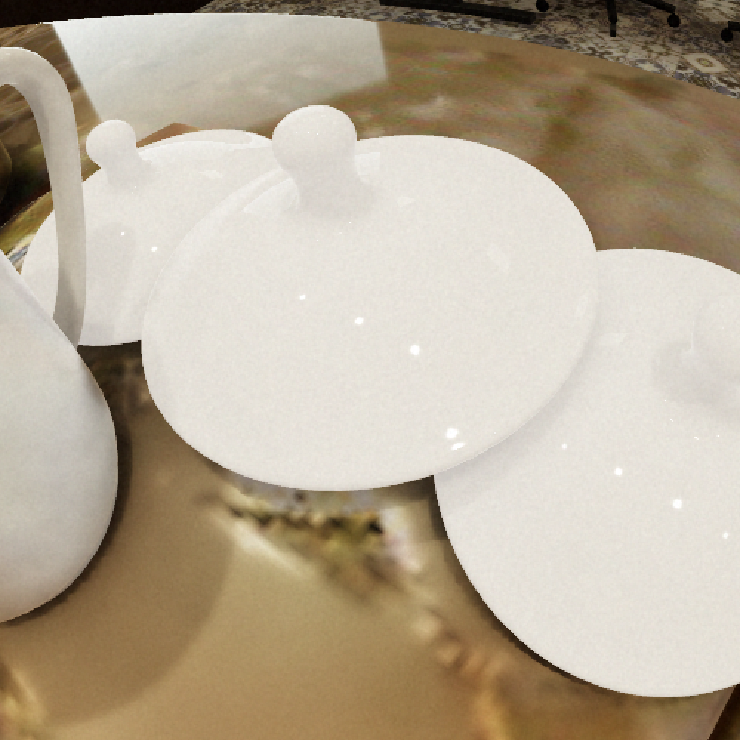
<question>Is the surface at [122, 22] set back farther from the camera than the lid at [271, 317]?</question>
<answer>Yes.</answer>
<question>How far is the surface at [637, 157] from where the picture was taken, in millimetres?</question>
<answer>Around 167 mm.</answer>
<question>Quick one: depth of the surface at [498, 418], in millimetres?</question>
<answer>Around 84 mm.</answer>
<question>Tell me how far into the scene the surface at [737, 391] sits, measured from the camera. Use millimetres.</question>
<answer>Around 75 mm.</answer>
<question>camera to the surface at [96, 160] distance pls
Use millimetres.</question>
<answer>Around 130 mm.</answer>
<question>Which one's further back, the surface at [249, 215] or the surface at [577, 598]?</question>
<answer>The surface at [249, 215].</answer>
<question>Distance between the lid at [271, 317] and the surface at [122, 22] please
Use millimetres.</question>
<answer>Around 409 mm.</answer>
